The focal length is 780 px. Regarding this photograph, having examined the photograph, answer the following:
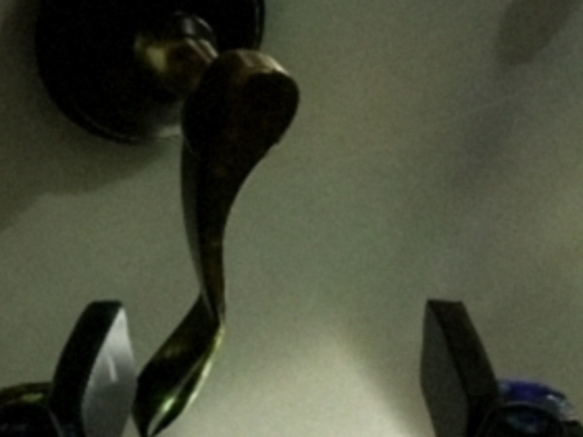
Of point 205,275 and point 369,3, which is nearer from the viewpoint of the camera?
point 205,275

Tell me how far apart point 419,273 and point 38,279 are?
177 mm

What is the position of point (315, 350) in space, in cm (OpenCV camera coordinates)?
(1.1, 6.0, 35.6)

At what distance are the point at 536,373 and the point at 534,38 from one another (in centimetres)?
26.8

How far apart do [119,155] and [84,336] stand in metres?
0.10

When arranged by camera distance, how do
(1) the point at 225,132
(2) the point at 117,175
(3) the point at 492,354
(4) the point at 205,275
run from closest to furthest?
1. (1) the point at 225,132
2. (4) the point at 205,275
3. (2) the point at 117,175
4. (3) the point at 492,354

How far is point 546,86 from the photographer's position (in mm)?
320

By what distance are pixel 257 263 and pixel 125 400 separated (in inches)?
5.70

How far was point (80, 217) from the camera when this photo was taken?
24.4 centimetres

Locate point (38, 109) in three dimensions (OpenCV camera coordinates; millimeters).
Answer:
(-69, -30, 215)

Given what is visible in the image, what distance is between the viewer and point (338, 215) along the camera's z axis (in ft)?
1.00

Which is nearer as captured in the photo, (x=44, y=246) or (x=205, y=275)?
(x=205, y=275)

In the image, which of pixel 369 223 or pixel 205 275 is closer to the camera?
pixel 205 275

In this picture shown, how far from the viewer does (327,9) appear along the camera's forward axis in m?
0.24

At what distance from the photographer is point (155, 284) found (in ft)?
0.91

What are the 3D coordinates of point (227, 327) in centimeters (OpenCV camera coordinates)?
(-2.6, 4.4, 31.4)

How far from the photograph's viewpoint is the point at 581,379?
1.785 ft

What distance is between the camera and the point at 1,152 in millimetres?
217

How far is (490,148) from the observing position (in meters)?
0.33

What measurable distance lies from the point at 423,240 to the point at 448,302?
19.1 cm

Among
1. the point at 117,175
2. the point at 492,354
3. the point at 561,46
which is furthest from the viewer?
the point at 492,354

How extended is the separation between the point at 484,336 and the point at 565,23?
0.19 meters

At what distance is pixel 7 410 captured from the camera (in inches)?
4.66
